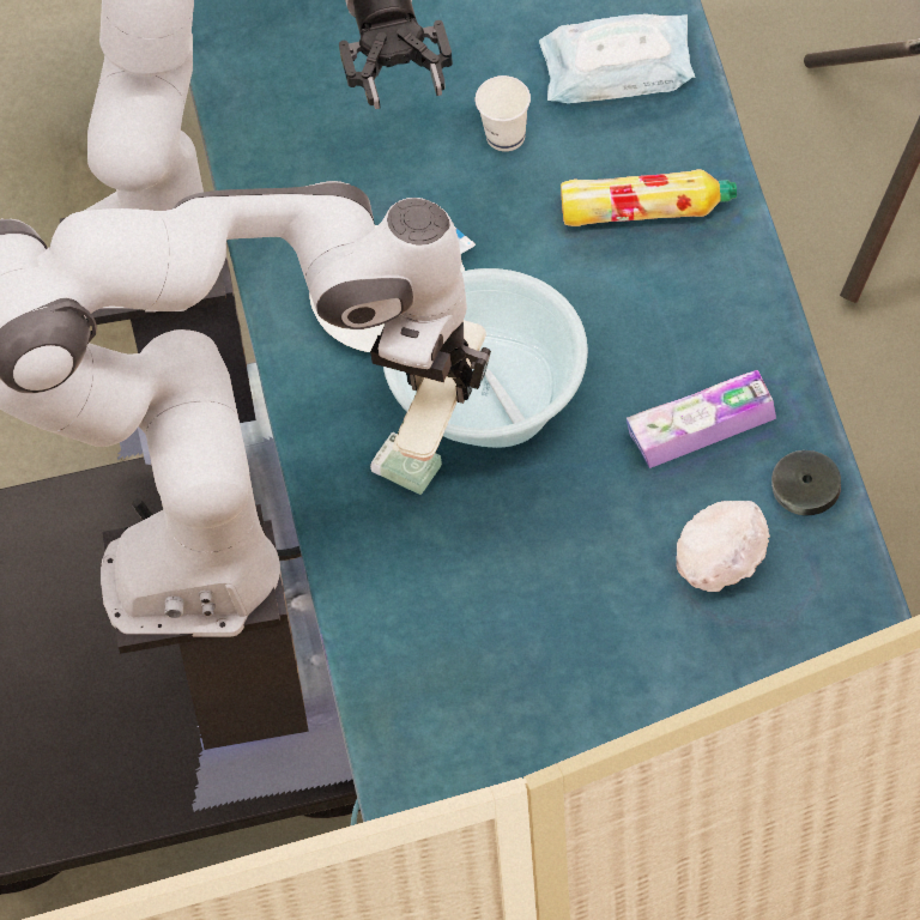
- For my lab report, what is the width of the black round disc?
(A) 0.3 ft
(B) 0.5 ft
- (A)
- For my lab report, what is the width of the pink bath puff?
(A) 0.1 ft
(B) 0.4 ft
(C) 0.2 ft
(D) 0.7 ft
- (B)
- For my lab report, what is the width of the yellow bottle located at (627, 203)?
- 0.2 ft
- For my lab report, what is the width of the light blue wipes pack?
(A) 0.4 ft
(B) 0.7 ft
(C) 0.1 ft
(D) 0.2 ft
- (A)
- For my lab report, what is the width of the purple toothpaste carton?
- 0.2 ft
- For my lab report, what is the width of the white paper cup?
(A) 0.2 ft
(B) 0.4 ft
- (A)
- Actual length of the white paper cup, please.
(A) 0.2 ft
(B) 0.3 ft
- (B)
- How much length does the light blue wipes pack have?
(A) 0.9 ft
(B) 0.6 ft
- (B)
